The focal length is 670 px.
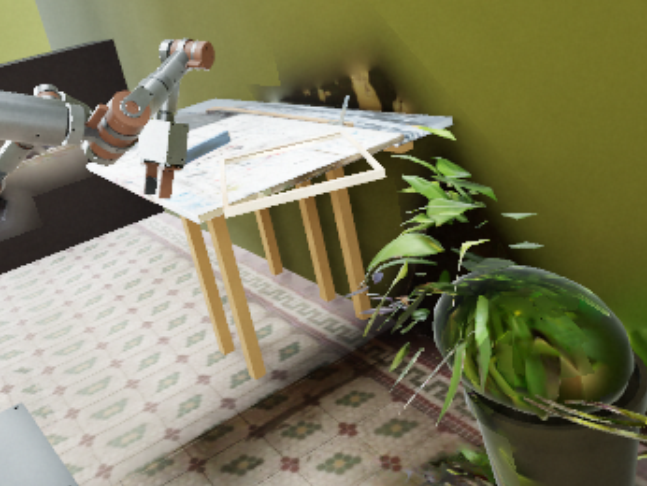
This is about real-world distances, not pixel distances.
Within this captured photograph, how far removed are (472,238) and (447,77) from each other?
0.478 meters

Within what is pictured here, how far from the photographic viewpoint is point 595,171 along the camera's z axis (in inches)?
60.32

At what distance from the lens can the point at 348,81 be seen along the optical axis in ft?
7.086

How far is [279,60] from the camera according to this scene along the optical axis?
2461 millimetres

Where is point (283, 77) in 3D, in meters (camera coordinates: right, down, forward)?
(-0.153, -0.632, 2.486)

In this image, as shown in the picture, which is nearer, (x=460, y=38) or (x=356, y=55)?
(x=460, y=38)

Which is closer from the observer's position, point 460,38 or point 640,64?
point 640,64

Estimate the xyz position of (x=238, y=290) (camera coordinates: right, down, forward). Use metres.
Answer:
(-0.283, 0.151, 2.212)

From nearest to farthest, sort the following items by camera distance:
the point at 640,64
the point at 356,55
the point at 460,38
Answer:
the point at 640,64, the point at 460,38, the point at 356,55

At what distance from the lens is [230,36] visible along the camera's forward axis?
2699mm

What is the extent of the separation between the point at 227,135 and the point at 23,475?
105.2 centimetres

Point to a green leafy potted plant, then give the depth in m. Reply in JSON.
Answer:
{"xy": [543, 352], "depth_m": 1.200}

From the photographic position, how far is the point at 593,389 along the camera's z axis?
3.926ft

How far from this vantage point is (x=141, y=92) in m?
1.053

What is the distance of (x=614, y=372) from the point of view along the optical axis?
1.209 m

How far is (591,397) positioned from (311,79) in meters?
1.508

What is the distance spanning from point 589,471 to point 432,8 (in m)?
1.152

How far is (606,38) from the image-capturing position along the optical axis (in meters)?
1.378
